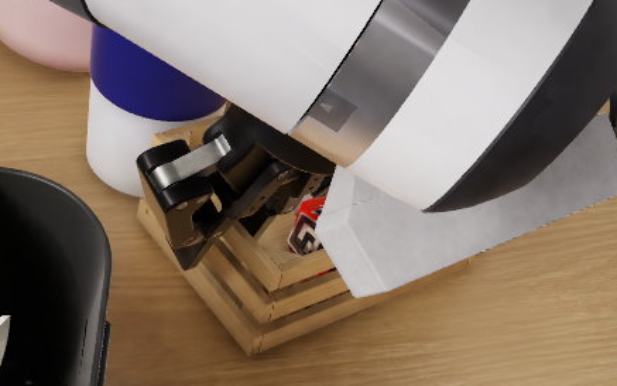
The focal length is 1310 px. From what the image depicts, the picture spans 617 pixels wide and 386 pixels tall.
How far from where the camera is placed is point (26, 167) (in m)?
0.721

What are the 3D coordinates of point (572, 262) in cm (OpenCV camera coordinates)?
(15.4, 4.1, 76.7)

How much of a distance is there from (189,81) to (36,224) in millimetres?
175

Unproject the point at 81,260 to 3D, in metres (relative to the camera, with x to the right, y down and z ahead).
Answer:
(-0.087, 0.026, 0.500)

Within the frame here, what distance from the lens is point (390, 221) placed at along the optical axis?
46.5cm

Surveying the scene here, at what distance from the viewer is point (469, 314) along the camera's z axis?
71.5cm

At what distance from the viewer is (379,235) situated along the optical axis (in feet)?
1.513

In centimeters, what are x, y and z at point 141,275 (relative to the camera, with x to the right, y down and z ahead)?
(-8.7, 4.3, 68.1)

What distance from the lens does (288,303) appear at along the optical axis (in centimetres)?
64.2

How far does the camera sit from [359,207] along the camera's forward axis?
18.07 inches

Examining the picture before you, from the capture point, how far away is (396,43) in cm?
33.6

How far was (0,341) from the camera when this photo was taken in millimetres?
420

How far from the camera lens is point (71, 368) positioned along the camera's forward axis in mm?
513
